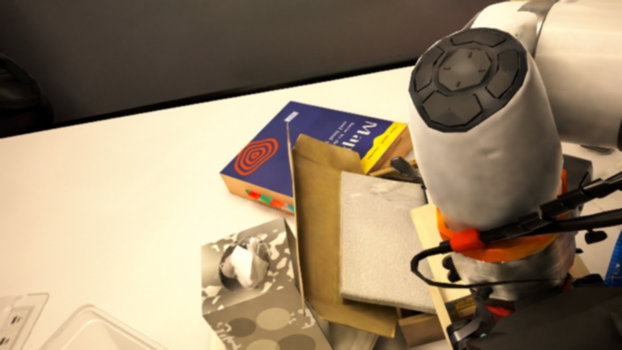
Which of these two is further from the camera: point [378, 61], point [445, 44]? Answer in a sentence.

In this photo, of point [378, 61] and point [445, 44], the more distant one is point [378, 61].

Is point [43, 155] nearer the camera than point [105, 285], or is it the reverse? Answer in a sentence.

Comparing point [43, 155] with point [105, 285], the nearer to the camera is point [105, 285].

how much further back is point [174, 301] compared to point [418, 313]
Answer in a sentence.

Along the optical axis, point [174, 301] is offset behind point [418, 313] by 6.2 inches.

